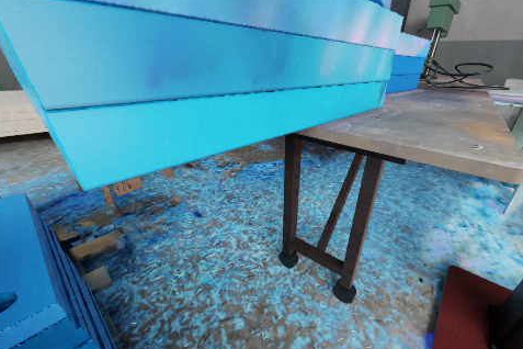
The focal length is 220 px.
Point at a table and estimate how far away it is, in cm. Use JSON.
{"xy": [461, 143], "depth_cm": 16.6}
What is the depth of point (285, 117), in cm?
16.1
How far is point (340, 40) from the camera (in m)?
0.175
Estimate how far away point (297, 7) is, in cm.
13.4
